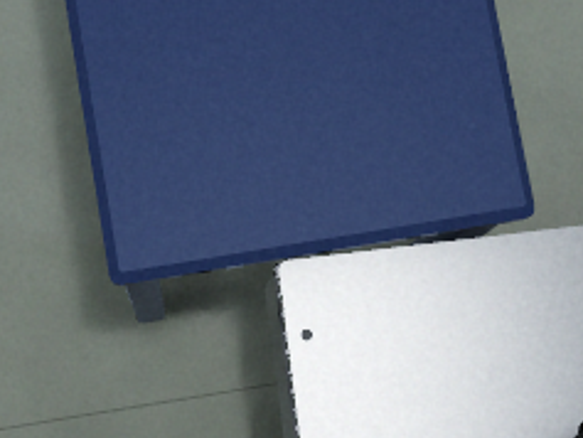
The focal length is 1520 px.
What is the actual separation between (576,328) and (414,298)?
0.420 ft

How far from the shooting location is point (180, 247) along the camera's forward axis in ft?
3.77

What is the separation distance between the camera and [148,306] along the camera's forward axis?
1425 millimetres

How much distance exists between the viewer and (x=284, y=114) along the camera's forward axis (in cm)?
117.2

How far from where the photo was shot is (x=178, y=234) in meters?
1.15

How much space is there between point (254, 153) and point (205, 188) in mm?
46

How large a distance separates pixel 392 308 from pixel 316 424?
0.11 meters

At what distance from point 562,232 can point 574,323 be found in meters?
0.07

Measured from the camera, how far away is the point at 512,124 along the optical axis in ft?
3.89

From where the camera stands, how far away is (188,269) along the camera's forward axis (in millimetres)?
1154

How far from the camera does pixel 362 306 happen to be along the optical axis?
3.921ft

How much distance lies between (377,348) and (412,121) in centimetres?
17.7

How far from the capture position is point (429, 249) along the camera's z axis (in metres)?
1.21

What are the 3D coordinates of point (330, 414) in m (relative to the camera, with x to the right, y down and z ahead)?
(0.031, 0.152, 1.180)

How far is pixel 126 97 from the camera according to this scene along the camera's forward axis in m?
1.17

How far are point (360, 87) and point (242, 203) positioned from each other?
5.04 inches

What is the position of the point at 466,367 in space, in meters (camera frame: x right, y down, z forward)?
(0.135, 0.116, 1.193)

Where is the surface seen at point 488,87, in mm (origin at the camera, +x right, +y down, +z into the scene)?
(150, -101, 1186)
